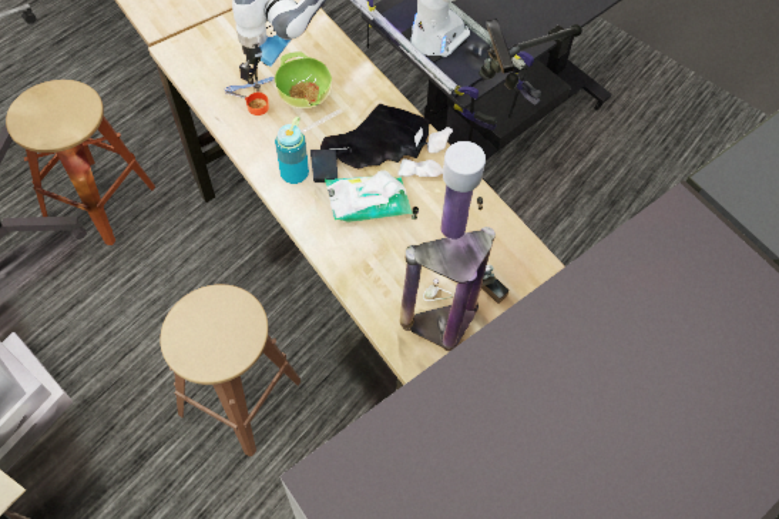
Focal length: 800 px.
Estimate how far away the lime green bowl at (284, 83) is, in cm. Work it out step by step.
Physical size ≈ 20.0 cm
Edges: (277, 69), (328, 95)
Apparent size = √((328 - 277)² + (95 - 69)²) = 57 px
Depth = focal length × physical size / apparent size = 800 × 20.0 / 57 = 280.7 cm
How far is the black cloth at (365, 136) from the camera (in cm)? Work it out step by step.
Physical size ≈ 36.8 cm
Edges: (320, 145), (430, 124)
Apparent size = √((430 - 320)² + (145 - 124)²) = 112 px
Depth = focal length × physical size / apparent size = 800 × 36.8 / 112 = 262.9 cm
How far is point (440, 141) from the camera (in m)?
2.615
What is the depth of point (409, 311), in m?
2.145
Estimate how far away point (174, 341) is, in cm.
252.1
